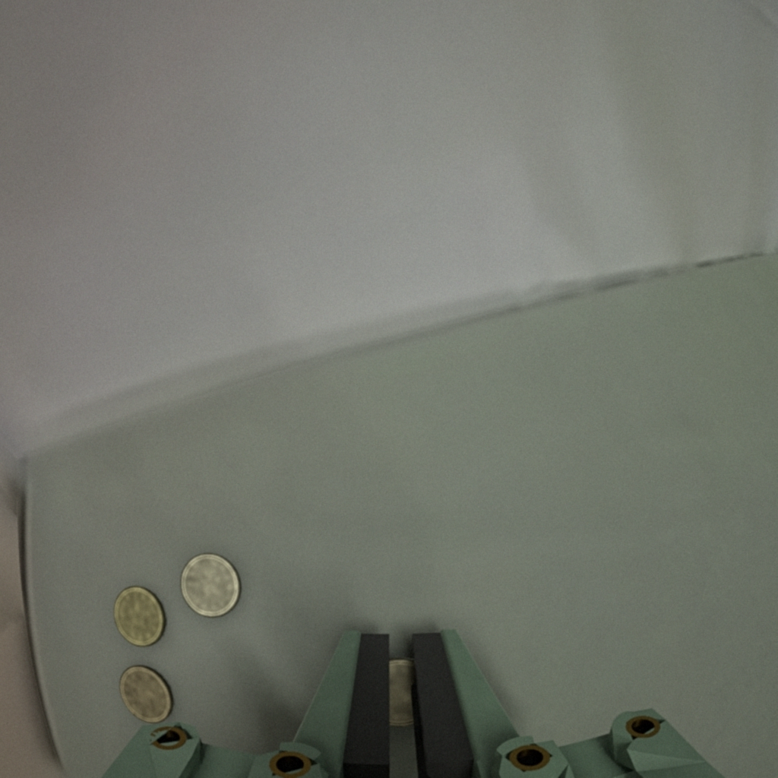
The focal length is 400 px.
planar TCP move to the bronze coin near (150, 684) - 8.5 cm left / 2.6 cm down
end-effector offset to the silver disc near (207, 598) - 6.3 cm left / 0.8 cm up / 2.1 cm forward
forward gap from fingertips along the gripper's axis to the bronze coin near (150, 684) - 0.7 cm
